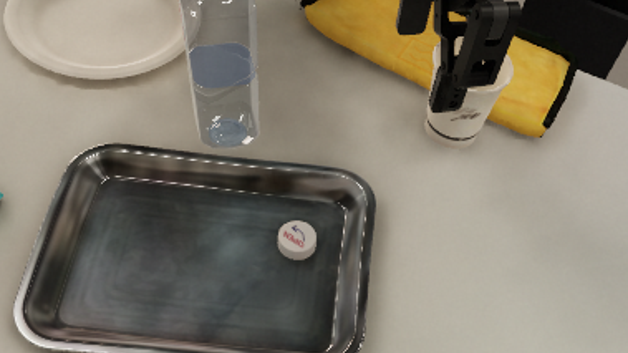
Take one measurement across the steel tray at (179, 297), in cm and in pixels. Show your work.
True size ~ 25.6 cm
Opposite edges: (35, 242), (369, 273)
Size in pixels = sqrt((369 - 35)**2 + (273 - 242)**2) = 335 px
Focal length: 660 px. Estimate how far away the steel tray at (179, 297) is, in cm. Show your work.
Depth = focal length * true size / size in pixels = 660 * 25.6 / 335 = 50.4 cm
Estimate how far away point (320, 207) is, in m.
0.58
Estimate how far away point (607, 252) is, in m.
0.61
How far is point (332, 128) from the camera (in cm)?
63.5
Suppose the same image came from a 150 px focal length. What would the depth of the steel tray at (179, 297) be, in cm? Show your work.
Depth = focal length * true size / size in pixels = 150 * 25.6 / 335 = 11.5 cm
